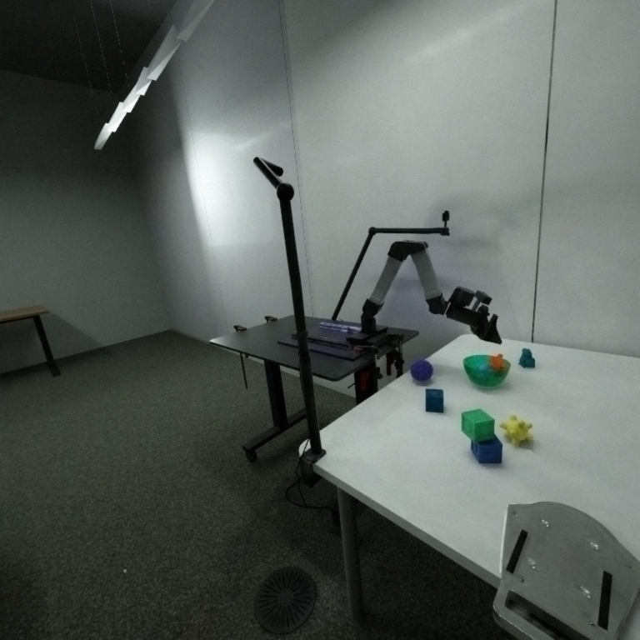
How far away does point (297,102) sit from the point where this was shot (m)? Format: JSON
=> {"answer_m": 2.13}
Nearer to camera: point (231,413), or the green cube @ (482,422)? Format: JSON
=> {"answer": "green cube @ (482,422)"}
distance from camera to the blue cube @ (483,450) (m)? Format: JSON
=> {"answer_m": 0.77}
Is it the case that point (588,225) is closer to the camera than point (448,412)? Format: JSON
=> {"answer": false}
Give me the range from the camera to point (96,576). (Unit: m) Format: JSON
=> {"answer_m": 1.25}
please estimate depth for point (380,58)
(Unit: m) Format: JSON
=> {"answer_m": 1.66}
